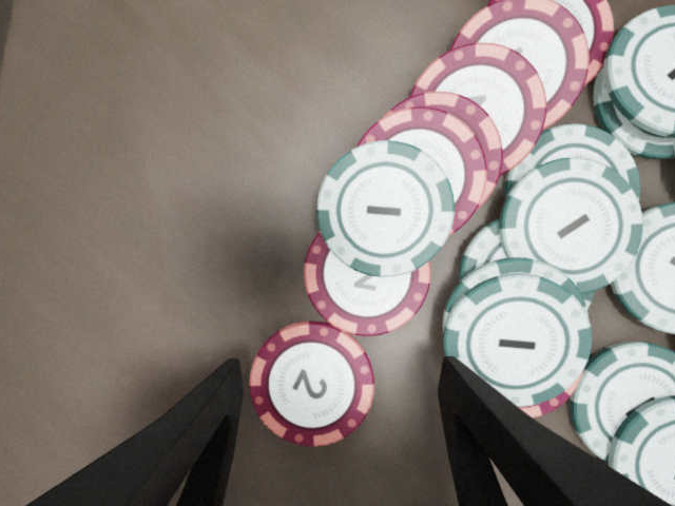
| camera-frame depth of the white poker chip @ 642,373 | 12.0 centimeters |
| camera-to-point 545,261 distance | 11.3 centimeters |
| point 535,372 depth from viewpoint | 11.1 centimeters |
